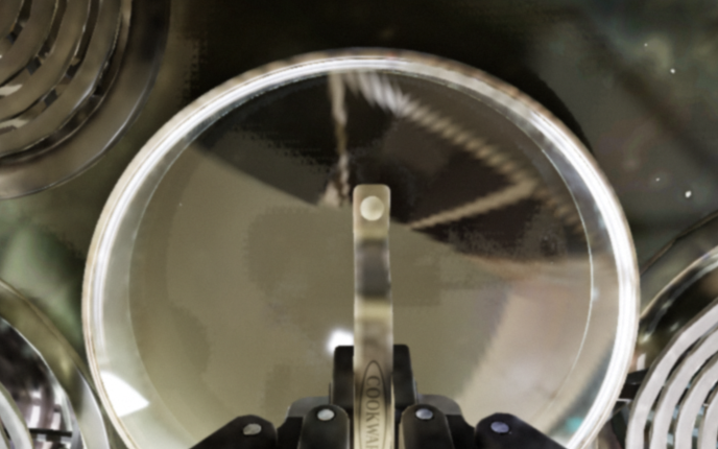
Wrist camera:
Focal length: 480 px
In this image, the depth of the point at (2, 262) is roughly 22.4 cm.
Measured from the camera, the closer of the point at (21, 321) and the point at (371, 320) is the point at (371, 320).
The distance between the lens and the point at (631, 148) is 21.1 cm.
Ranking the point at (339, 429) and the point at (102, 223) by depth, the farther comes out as the point at (102, 223).
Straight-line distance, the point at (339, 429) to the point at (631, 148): 17.8 cm.
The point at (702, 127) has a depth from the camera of 20.9 cm.
